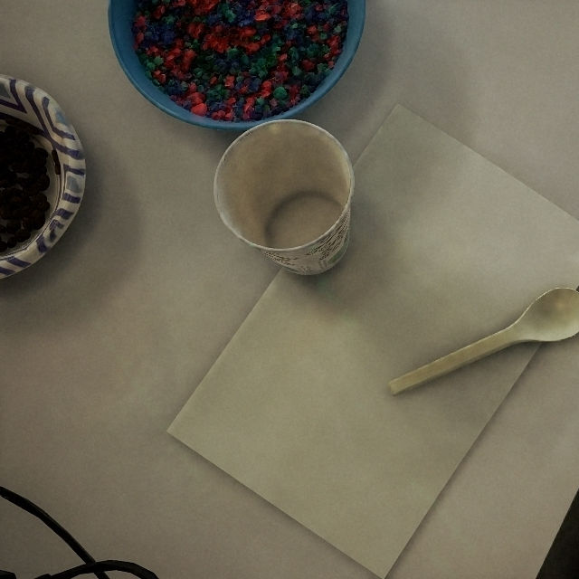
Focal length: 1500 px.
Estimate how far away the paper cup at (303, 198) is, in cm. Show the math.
Actual size ≈ 9.4 cm
Edge pixels: (226, 150), (349, 227)
Size in the image = √((349 - 226)² + (227 - 150)²) = 145 px
Depth = focal length × actual size / size in the image = 1500 × 9.4 / 145 = 97.2 cm
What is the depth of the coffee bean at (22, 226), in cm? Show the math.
Actual size ≈ 4.1 cm
Edge pixels: (6, 243), (48, 201)
Size in the image = √((48 - 6)² + (243 - 201)²) = 59 px
Depth = focal length × actual size / size in the image = 1500 × 4.1 / 59 = 104.2 cm
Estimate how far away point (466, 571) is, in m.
1.00
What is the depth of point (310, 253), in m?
0.96
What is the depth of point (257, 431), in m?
1.02
